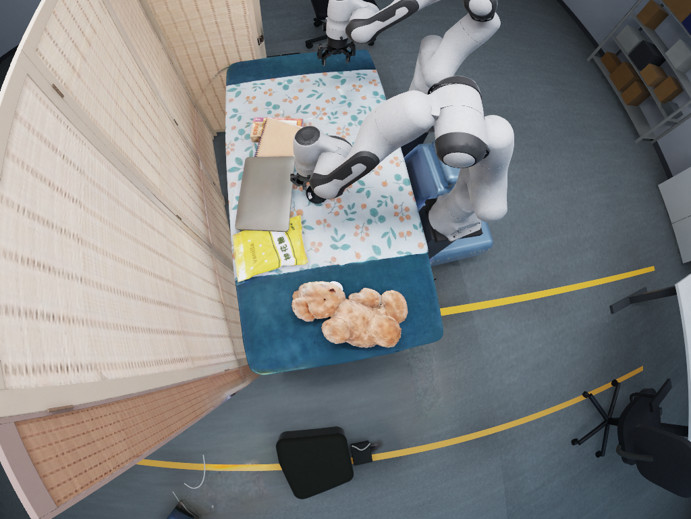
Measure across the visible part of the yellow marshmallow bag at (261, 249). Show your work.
Actual size ≈ 25.5 cm
Edge pixels: (234, 257), (302, 239)
Size in pixels = sqrt((302 - 234)^2 + (257 - 239)^2) = 70 px
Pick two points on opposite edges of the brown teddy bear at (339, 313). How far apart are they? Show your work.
Actual size ≈ 35.2 cm
Edge pixels: (291, 306), (400, 322)
Size in pixels = sqrt((400 - 291)^2 + (322 - 306)^2) = 110 px
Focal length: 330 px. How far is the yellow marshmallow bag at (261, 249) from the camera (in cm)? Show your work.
Distance = focal length * actual size / size in pixels = 330 * 25.5 / 70 = 120.2 cm
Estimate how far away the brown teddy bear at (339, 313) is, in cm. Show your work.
Distance = focal length * actual size / size in pixels = 330 * 35.2 / 110 = 105.6 cm
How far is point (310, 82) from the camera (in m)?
1.365
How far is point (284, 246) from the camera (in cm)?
114.9
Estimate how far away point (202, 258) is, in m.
1.126
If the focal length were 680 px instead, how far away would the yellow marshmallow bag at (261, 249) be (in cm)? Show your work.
Distance = focal length * actual size / size in pixels = 680 * 25.5 / 70 = 247.7 cm
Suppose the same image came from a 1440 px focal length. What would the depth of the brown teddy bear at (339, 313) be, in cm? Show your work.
Distance = focal length * actual size / size in pixels = 1440 * 35.2 / 110 = 460.8 cm
